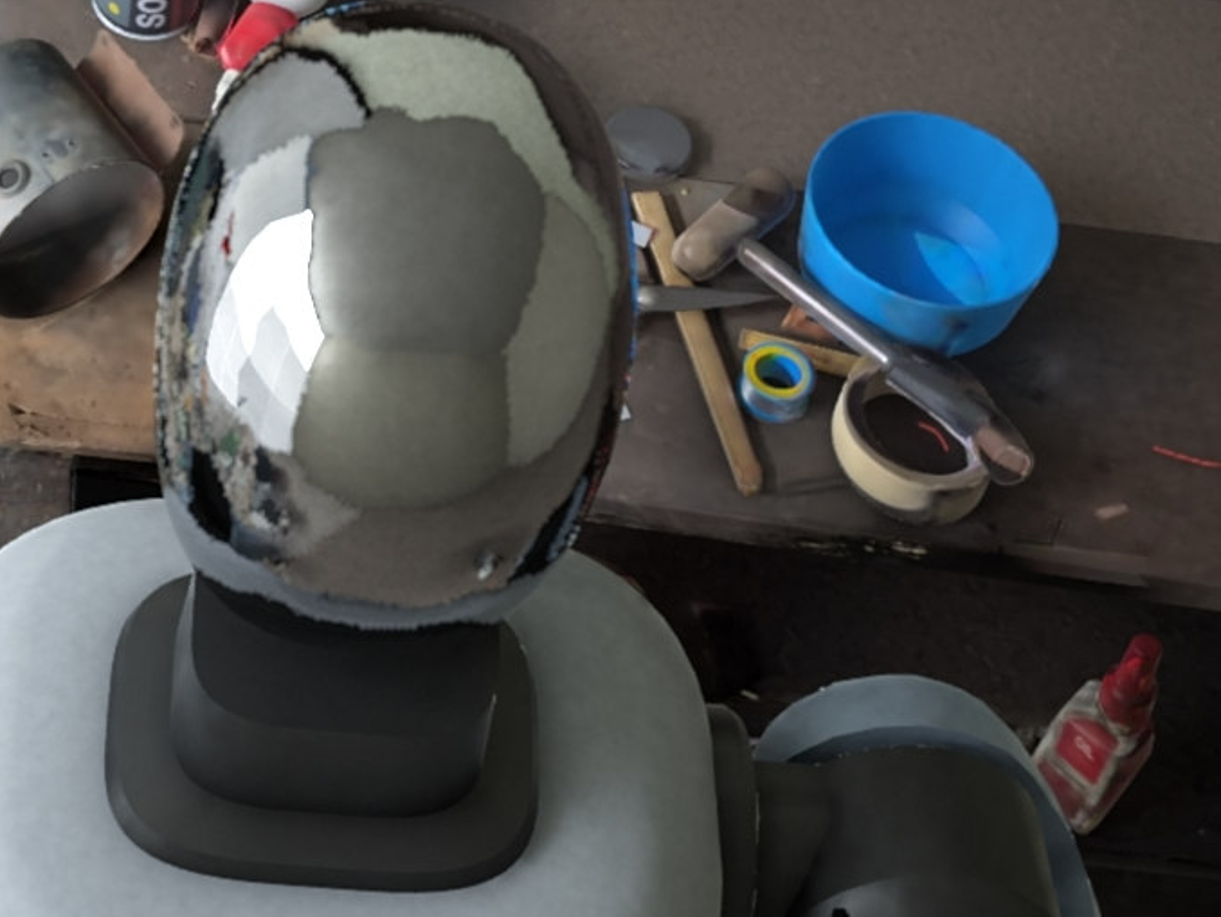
Tell me how wide the blue plastic tub is. ~0.15 metres
Please report the distance between the lens and the blue plastic tub. ~1.86 metres
How far back from the lens is the grey metal cylinder located at (45, 136)? ~1.67 metres
